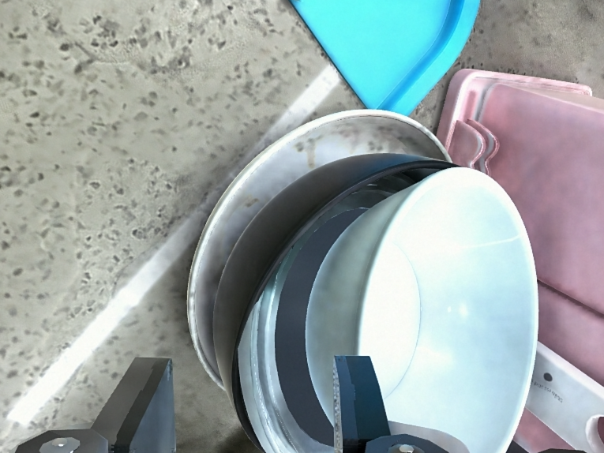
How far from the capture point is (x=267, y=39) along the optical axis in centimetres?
30.8

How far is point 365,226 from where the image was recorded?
0.872ft

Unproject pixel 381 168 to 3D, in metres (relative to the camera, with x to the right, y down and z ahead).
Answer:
(0.034, -0.025, 0.276)

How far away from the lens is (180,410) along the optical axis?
1.213 ft

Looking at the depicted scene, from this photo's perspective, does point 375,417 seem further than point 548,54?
No

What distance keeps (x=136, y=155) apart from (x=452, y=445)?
230mm

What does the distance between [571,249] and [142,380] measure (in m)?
0.290

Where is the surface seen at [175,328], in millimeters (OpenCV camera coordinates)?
(-68, 55, 345)

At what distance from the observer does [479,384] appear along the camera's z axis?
0.342 m

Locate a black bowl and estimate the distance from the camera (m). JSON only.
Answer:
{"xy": [273, 237], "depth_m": 0.270}

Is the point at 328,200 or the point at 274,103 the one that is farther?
the point at 274,103

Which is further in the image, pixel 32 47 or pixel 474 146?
pixel 474 146

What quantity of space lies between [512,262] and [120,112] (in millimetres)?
211

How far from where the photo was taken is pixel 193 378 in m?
0.366

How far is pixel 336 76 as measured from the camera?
33.8 cm

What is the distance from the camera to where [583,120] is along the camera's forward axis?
33.6 cm

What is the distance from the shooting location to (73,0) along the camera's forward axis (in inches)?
10.07

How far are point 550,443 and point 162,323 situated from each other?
22.9cm
